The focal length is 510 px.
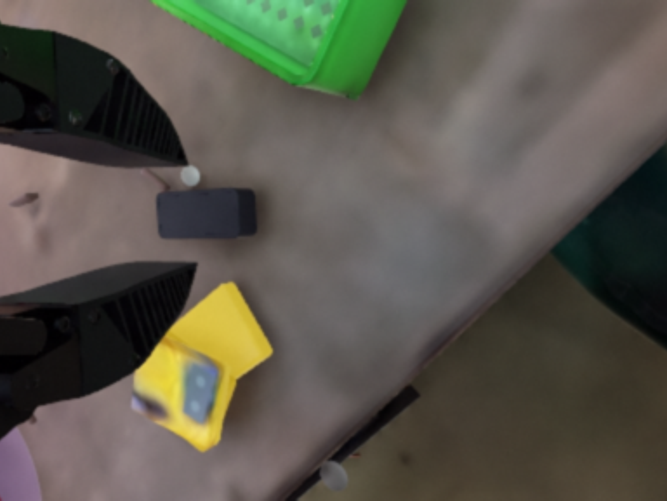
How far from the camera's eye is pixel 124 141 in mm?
141

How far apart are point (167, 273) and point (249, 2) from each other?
9.6 centimetres

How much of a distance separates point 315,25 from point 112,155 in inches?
2.94

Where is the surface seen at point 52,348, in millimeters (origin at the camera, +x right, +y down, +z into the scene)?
(-60, 21, 114)

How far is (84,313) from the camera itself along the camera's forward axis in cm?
12.2

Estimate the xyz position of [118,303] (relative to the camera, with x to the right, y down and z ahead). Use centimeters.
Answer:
(-5.5, 1.4, 13.6)

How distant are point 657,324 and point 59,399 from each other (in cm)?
65.7

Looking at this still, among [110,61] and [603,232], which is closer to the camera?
[110,61]

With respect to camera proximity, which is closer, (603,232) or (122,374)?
(122,374)

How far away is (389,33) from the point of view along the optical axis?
0.158 metres

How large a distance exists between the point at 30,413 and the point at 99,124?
6.9cm

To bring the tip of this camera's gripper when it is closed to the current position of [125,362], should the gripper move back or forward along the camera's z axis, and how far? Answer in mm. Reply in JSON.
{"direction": "back", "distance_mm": 43}

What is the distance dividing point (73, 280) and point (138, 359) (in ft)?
0.102

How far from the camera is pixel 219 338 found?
0.195 meters

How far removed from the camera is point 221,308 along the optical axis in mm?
194

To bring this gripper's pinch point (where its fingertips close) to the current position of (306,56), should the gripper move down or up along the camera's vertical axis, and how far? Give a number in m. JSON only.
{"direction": "up", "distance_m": 0.051}

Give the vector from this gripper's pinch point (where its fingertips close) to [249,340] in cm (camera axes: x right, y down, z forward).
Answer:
(3.0, 4.5, 0.7)

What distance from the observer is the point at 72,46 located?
0.397 ft

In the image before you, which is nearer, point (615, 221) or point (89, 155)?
point (89, 155)

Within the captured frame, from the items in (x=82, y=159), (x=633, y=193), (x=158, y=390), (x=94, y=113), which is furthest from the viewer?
(x=633, y=193)

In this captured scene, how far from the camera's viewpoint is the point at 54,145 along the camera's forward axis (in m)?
0.137

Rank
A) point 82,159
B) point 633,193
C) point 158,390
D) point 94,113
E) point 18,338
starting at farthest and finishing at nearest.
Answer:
point 633,193
point 158,390
point 82,159
point 94,113
point 18,338

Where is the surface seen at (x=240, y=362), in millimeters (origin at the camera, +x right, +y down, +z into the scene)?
(-34, 42, 192)

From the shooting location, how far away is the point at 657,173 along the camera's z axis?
575 millimetres

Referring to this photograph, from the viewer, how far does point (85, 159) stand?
15.9 centimetres

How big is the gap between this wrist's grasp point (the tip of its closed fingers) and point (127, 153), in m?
0.036

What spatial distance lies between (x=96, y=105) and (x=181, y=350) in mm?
92
